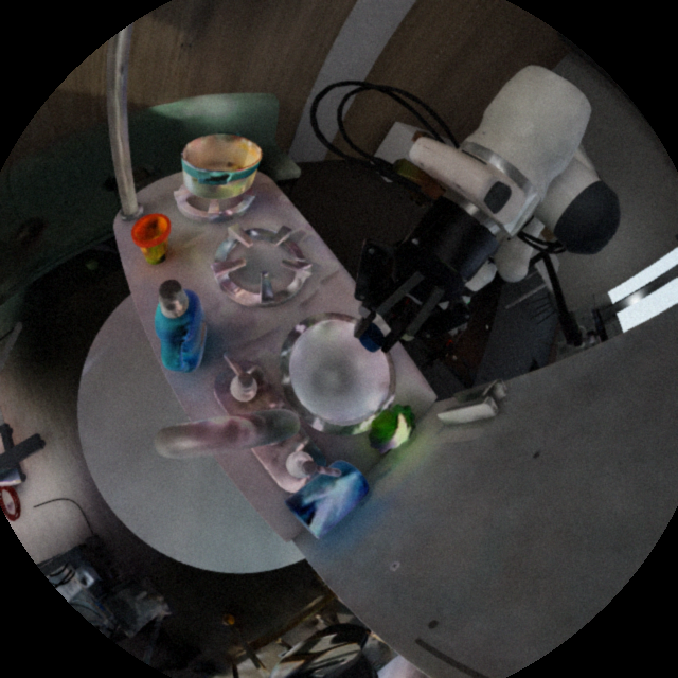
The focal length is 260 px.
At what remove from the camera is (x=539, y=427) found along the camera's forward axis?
153 mm

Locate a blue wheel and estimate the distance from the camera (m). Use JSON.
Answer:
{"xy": [371, 333], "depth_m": 0.294}

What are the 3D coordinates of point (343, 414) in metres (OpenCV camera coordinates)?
(0.007, 0.107, 0.357)

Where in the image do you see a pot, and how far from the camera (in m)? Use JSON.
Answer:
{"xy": [209, 160], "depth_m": 0.340}

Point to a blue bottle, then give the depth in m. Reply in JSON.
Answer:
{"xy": [178, 341], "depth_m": 0.185}

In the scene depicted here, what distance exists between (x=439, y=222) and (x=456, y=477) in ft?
0.696

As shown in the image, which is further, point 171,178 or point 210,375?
point 171,178

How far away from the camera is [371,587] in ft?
0.374

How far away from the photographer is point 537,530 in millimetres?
81

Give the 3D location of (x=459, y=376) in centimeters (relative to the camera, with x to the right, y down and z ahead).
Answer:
(45.9, 14.4, 91.6)

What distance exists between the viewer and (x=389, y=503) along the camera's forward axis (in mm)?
205

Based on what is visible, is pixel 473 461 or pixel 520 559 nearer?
pixel 520 559

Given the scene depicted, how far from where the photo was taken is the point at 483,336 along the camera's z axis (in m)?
1.068

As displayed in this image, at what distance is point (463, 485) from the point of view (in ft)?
0.535

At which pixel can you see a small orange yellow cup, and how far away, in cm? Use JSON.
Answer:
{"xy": [149, 235], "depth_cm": 26.6}

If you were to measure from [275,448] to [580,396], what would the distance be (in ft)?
0.945

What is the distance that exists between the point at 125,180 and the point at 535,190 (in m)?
0.463

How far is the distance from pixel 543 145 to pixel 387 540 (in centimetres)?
32.5

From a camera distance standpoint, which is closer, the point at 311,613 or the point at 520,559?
the point at 520,559

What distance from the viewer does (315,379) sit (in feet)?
1.257

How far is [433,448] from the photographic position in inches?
9.86
